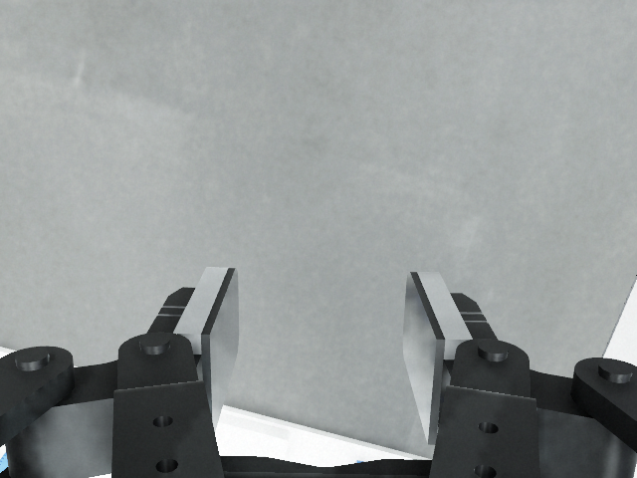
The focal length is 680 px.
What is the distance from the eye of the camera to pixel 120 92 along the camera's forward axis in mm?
431

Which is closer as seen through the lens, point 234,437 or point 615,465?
point 615,465

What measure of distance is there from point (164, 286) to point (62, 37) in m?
0.172

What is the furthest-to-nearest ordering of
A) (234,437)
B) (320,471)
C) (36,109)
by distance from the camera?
(234,437)
(36,109)
(320,471)

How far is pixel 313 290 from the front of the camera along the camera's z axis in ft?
1.514

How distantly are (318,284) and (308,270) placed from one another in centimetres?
1.2

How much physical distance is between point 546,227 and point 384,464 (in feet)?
1.245

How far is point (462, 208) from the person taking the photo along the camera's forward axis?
17.32 inches

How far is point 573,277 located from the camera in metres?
0.449

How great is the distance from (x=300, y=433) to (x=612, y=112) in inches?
11.74

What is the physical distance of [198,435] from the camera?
0.271 ft

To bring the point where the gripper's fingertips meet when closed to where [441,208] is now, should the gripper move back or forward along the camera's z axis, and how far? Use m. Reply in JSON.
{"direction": "forward", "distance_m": 0.286}

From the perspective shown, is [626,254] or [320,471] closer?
[320,471]

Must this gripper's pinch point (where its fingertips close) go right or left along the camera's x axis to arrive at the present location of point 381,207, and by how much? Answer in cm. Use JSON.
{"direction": "right", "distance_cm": 4.0}

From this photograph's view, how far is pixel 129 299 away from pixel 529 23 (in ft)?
1.029

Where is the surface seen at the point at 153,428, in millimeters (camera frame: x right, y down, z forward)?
(-20, 23, 84)

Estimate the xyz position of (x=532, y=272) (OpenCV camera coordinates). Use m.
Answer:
(0.141, 0.022, 0.449)

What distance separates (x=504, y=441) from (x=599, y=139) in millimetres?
382

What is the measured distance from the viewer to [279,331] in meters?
0.471

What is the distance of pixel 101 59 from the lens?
42.6 cm

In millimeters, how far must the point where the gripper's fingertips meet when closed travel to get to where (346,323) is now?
315

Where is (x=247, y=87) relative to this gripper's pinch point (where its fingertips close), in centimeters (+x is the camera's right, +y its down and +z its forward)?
(-4.5, -11.3, 27.1)

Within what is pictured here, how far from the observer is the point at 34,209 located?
0.456m

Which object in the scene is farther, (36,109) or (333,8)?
(36,109)

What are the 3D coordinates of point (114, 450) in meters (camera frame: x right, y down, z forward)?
(-0.024, 0.025, 0.079)

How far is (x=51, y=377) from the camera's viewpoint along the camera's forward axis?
0.104 m

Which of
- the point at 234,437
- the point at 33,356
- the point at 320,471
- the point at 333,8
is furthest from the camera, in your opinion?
the point at 234,437
